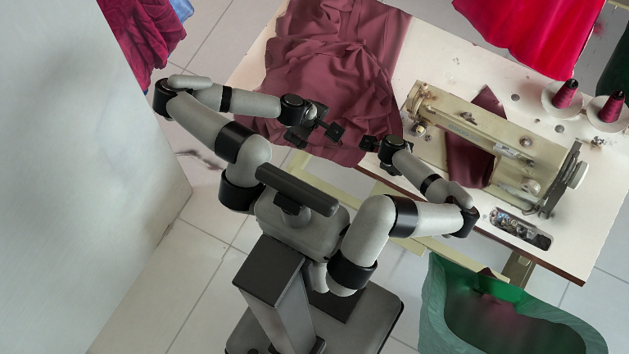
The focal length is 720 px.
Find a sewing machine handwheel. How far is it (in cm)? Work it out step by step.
Pixel: (573, 172)
Edges: (567, 186), (580, 160)
Size in pixels = √((580 − 567)² + (186 − 160)²) = 29 px
Physical size ≈ 7.6 cm
Distance = focal length × physical size / size in pixels = 720 × 7.6 / 29 = 188.7 cm
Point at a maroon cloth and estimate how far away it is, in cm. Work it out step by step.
Pixel: (338, 15)
Edges: (289, 3), (402, 47)
Size in pixels = √((402 − 289)² + (47 − 3)²) = 121 px
Physical size ≈ 39.5 cm
Distance = focal length × physical size / size in pixels = 720 × 39.5 / 121 = 235.0 cm
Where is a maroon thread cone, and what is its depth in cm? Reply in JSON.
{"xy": [615, 103], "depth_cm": 202.1}
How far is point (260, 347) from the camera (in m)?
2.500
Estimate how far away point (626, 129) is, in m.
2.087
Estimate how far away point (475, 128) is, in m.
1.922
